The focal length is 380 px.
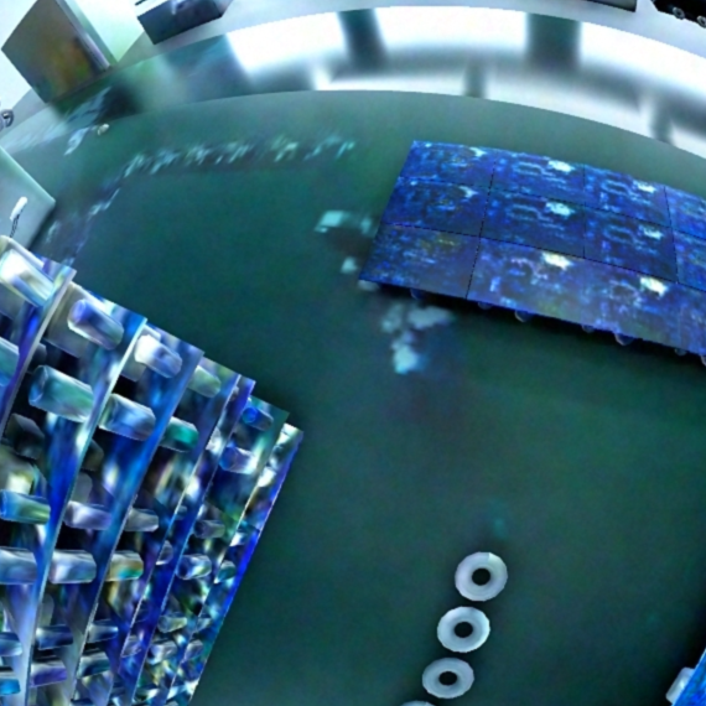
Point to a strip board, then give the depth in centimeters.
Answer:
[603, 193], 12.6 centimeters

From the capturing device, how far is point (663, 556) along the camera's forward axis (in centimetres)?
8.5

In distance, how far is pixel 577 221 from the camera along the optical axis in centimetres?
12.5

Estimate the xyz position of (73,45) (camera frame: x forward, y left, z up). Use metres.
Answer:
(0.478, 0.623, 0.658)

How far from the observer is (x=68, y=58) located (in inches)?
20.57

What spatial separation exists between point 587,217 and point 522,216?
28 mm

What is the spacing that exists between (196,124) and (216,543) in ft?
0.991

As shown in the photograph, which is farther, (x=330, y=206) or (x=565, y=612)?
(x=330, y=206)

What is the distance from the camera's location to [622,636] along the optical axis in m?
0.079

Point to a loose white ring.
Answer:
[460,614]

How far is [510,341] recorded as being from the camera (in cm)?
12.9

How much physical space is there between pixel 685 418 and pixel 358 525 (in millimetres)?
123

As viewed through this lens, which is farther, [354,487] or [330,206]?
[330,206]

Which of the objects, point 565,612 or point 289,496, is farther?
point 289,496

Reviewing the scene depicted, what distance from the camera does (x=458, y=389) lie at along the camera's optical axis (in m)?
0.128

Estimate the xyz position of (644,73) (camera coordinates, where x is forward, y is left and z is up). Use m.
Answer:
(0.166, -0.212, 0.202)

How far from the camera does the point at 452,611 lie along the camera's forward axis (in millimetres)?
98

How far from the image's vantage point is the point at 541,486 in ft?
0.355

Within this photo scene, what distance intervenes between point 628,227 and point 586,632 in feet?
0.488
